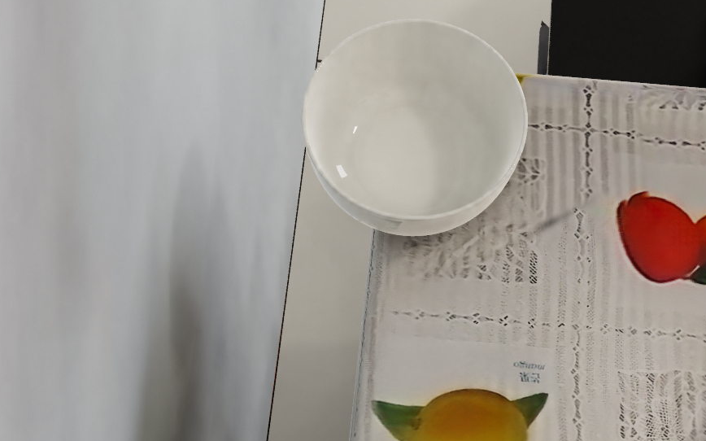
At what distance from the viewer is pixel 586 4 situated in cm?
138.7

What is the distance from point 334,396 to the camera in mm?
1484

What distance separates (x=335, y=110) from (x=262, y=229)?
49.7cm

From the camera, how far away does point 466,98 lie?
0.776m

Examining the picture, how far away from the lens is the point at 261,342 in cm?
133.1

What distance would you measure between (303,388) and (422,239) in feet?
2.485

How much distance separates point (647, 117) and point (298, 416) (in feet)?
2.564

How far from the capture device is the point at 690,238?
75.8 centimetres

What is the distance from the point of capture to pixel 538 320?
0.739 m

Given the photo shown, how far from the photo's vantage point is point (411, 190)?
76.3 centimetres

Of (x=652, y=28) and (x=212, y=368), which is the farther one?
(x=652, y=28)

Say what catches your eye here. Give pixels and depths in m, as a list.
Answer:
- white bowl (396,144): 0.776 m

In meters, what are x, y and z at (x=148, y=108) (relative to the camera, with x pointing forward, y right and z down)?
(0.702, -0.111, -0.061)

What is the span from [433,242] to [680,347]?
0.500ft

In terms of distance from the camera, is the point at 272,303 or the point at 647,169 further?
the point at 272,303

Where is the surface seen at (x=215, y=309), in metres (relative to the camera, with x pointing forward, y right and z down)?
(1.005, -0.106, 0.069)

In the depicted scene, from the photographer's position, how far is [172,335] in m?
0.830

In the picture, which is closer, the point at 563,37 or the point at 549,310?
the point at 549,310
